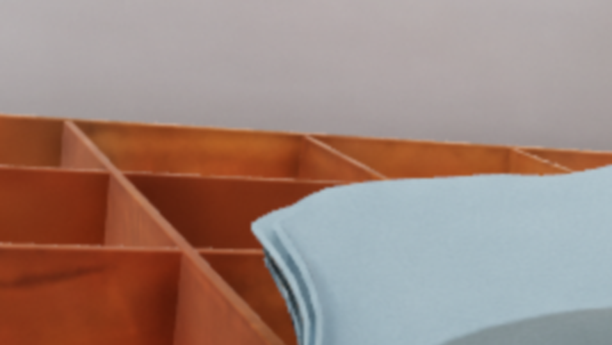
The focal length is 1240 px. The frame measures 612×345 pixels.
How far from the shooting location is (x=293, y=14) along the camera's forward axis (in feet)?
1.628

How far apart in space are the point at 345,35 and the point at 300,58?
21 mm

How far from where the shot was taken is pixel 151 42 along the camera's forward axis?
484 millimetres

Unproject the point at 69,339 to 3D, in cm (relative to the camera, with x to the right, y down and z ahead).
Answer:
(-5.0, 3.5, 26.1)

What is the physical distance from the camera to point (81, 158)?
1.265 ft

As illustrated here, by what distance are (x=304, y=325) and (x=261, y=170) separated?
262 millimetres

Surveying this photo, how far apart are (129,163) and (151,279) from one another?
0.170 m

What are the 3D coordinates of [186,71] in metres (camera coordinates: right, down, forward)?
(-0.047, -0.039, 0.490)

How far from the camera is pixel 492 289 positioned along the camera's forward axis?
20.6 centimetres

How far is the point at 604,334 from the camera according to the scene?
0.642ft

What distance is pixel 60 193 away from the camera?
0.339 metres

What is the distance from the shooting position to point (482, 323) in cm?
19.6

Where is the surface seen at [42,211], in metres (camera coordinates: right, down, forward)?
(-0.072, 0.011, 0.338)

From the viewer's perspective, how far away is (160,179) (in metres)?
0.347

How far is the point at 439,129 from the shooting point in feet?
1.712
